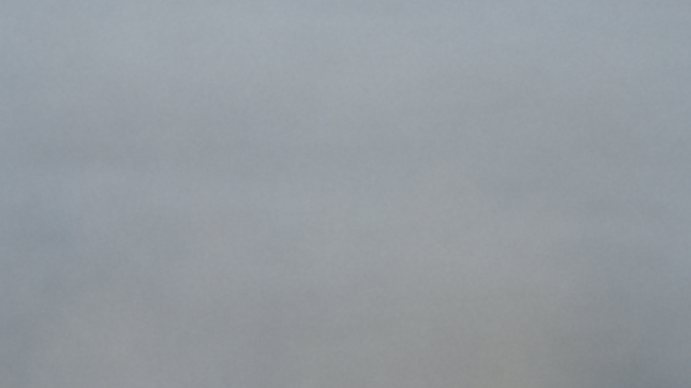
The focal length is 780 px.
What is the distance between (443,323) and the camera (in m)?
0.07

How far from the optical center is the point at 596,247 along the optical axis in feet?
0.23

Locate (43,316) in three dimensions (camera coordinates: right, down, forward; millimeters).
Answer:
(-29, 12, 73)

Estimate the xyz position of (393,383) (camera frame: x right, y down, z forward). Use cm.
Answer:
(0.5, 1.9, 7.9)

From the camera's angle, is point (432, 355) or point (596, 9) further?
point (432, 355)

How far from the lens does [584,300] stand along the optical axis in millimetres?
72

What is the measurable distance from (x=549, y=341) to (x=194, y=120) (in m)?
0.04

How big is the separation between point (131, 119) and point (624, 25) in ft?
0.12

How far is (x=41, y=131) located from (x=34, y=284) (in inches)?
0.68

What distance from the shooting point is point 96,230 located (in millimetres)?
67

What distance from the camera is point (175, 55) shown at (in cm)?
5.7

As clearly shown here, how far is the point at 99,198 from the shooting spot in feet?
0.21

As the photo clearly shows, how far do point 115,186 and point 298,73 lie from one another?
0.02 m

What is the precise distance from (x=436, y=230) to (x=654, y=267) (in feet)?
0.06

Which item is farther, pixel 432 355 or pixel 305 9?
pixel 432 355

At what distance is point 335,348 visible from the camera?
7.6cm

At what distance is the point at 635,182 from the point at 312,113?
0.03 m

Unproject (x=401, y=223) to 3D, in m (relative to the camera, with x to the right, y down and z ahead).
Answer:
(0.005, 0.002, 0.067)

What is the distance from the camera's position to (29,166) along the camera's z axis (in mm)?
63

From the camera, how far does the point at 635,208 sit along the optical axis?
6.6 centimetres
